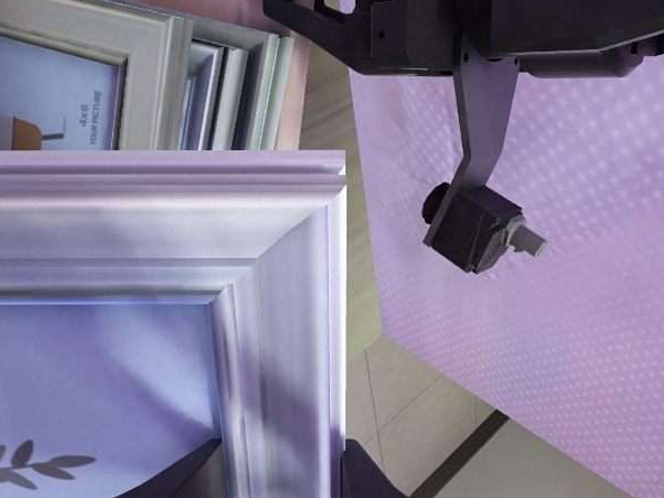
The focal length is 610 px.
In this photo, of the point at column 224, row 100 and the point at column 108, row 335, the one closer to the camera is the point at column 108, row 335.
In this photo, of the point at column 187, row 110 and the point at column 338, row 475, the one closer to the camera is the point at column 338, row 475.
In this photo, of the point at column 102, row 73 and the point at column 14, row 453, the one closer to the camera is the point at column 14, row 453.
